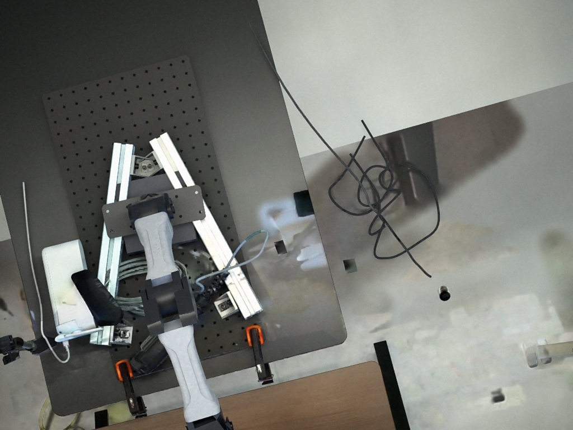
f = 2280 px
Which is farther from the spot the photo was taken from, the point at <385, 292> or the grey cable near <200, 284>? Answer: the point at <385, 292>
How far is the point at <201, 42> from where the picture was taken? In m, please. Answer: 4.61 meters
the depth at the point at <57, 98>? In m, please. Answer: 4.60 meters
